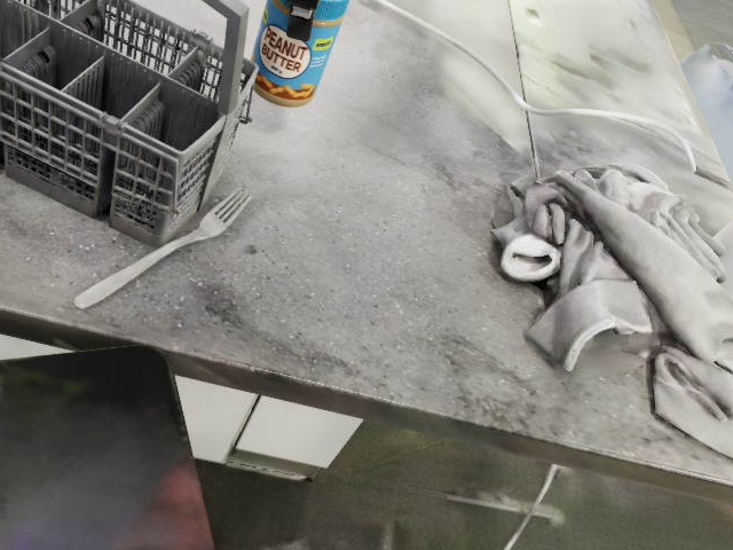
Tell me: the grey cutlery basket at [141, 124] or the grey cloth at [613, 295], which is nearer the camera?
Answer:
the grey cutlery basket
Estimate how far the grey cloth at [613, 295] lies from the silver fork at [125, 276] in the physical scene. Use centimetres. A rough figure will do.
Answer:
around 46 centimetres
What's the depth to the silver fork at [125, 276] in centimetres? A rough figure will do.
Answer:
around 57 centimetres
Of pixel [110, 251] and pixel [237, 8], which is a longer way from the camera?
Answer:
pixel [110, 251]
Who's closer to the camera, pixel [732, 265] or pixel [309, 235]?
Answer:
pixel [309, 235]
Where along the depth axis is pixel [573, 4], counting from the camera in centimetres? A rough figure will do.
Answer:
around 129 centimetres
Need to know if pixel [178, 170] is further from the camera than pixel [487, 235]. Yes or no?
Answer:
no
